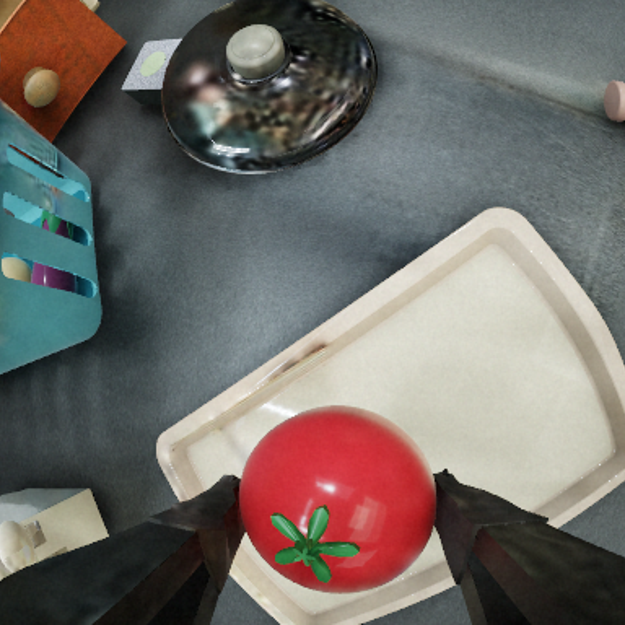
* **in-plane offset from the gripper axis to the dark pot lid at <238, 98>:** left 4.9 centimeters, up 12.4 centimeters
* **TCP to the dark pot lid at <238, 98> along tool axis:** 10.4 centimeters
